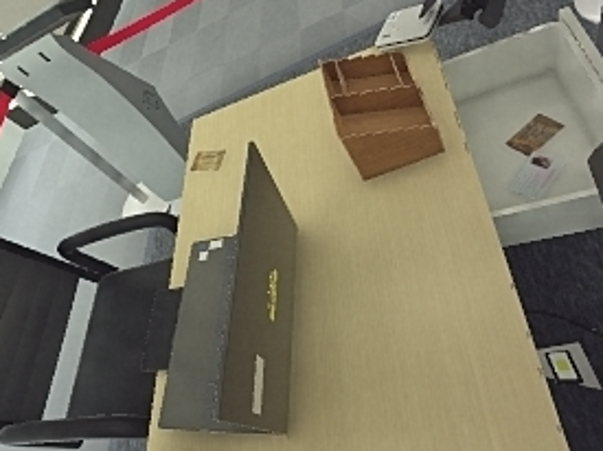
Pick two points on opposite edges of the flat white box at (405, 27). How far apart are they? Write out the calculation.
True span ≈ 12.2 cm
Edge pixels: (379, 34), (440, 19)
Apparent span = √((440 − 379)² + (34 − 19)²) = 63 px
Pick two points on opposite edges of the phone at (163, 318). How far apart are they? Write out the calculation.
True span ≈ 14.9 cm
Edge pixels: (153, 371), (169, 289)
Apparent span = √((169 − 153)² + (371 − 289)²) = 84 px
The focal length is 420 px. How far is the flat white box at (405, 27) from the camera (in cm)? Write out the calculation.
Depth = focal length × true span ÷ apparent span = 420 × 12.2 ÷ 63 = 81.3 cm
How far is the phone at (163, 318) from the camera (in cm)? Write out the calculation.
Depth = focal length × true span ÷ apparent span = 420 × 14.9 ÷ 84 = 74.5 cm
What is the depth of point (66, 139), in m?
1.71
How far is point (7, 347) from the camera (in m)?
1.05
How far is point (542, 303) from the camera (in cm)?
114.1
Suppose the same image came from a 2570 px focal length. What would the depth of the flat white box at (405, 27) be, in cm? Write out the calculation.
Depth = focal length × true span ÷ apparent span = 2570 × 12.2 ÷ 63 = 497.7 cm
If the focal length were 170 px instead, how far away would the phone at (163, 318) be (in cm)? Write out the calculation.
Depth = focal length × true span ÷ apparent span = 170 × 14.9 ÷ 84 = 30.2 cm
